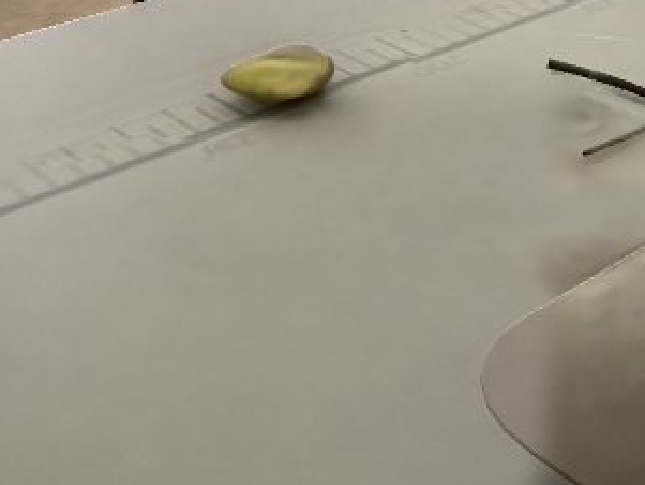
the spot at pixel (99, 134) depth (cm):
20.1
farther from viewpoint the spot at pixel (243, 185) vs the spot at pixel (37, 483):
spot at pixel (243, 185)
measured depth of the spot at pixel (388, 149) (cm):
19.6
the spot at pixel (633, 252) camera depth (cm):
17.0
